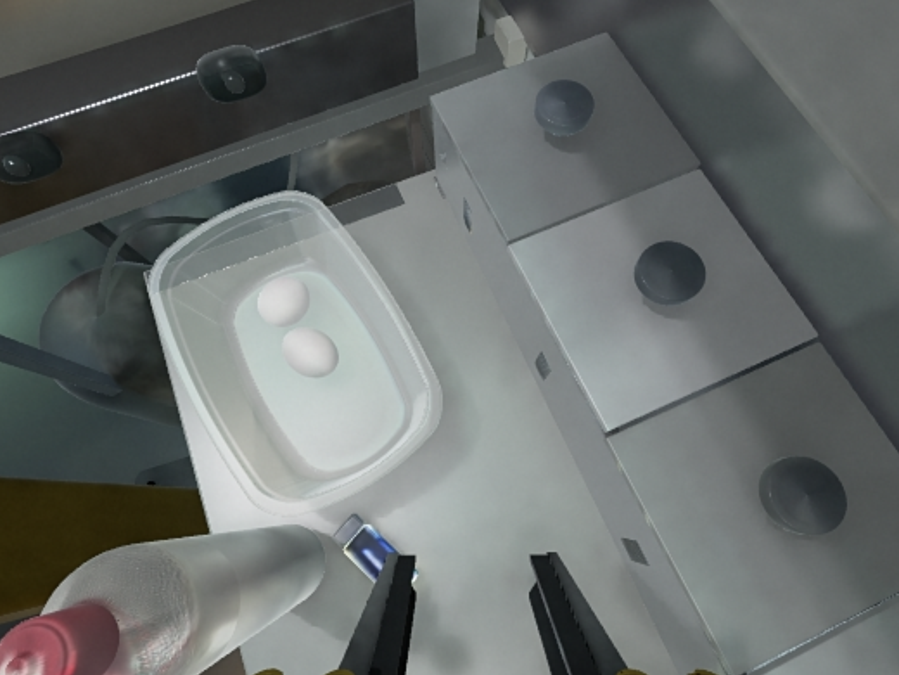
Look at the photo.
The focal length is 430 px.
Input: How far does the arm still need to advance before the fingertips are even with the white egg at (x=282, y=307)?
A) 31.0 centimetres
B) 46.9 centimetres
C) 20.5 centimetres
Output: C) 20.5 centimetres
Input: Compute the x-y correction (end-effector frame, no approach) needed to point the gripper at the white egg at (x=282, y=307).
A) left by 15.9 centimetres, down by 13.0 centimetres
B) right by 15.9 centimetres, up by 13.0 centimetres
C) left by 15.9 centimetres, up by 13.0 centimetres
D) right by 15.9 centimetres, down by 13.0 centimetres
Output: C) left by 15.9 centimetres, up by 13.0 centimetres
Input: Is the blue lighter still farther away than 28 centimetres along the line the tool tip is pointing?
A) No
B) Yes
Output: A) No
Input: What's nearer the fingertips, the point at (x=543, y=308) or the point at (x=633, y=94)?
A) the point at (x=633, y=94)
B) the point at (x=543, y=308)
Output: B) the point at (x=543, y=308)
